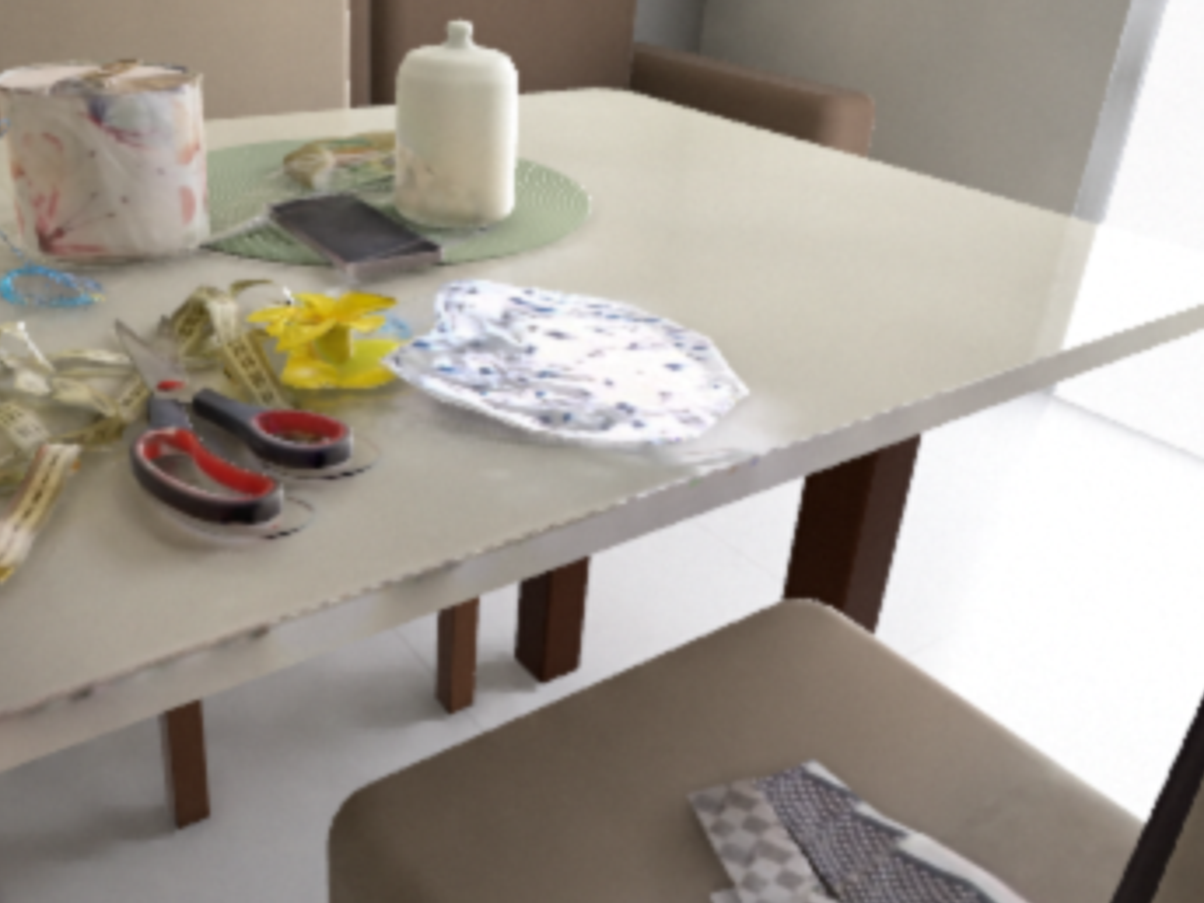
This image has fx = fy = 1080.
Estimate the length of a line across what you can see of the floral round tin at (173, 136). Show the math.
Real size ≈ 14.1 cm
Edges: (173, 66), (173, 259)
Size in the image = 259 - 66 = 193 px
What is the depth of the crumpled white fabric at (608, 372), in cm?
57.9
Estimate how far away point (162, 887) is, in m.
1.188
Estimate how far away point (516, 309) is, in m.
0.586
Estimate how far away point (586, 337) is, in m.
0.591
